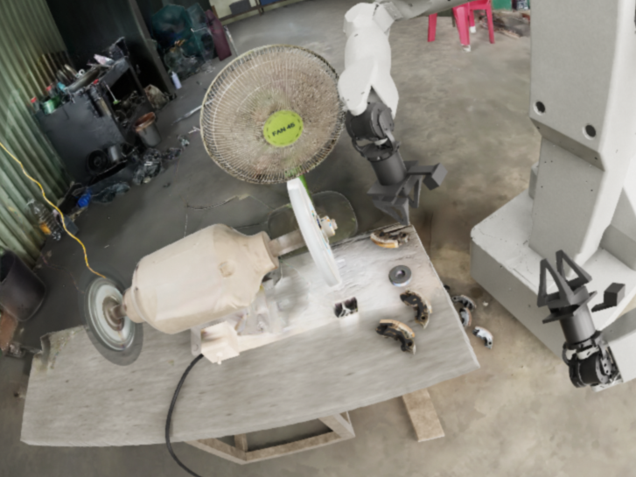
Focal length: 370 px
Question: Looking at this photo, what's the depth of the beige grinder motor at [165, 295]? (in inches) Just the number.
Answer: 24.0

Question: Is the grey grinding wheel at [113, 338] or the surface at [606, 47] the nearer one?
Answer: surface at [606, 47]

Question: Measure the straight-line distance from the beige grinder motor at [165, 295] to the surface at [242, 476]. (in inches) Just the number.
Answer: 28.6

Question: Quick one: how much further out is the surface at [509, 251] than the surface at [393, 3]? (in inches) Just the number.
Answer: 7.7

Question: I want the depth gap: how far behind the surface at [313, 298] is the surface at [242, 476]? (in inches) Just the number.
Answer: 7.8

